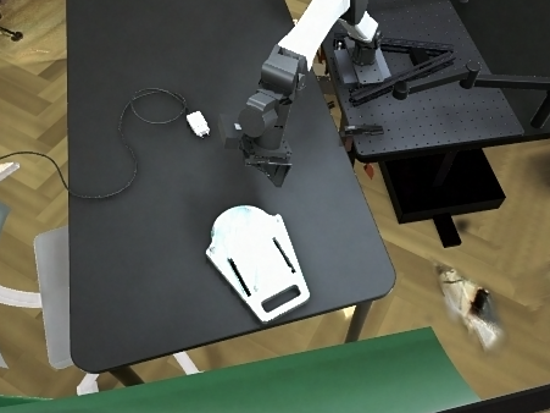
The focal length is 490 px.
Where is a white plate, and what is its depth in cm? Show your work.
Pixel: (254, 242)
Edges: (225, 278), (290, 243)
Size in the image = √((290 - 225)² + (278 - 243)²) = 74 px
Real size ≈ 16.3 cm
Depth = focal length × real size / size in the image = 490 × 16.3 / 74 = 107.9 cm
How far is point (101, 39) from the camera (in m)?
1.490
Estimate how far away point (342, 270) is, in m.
1.101
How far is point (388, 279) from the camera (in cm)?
109.5
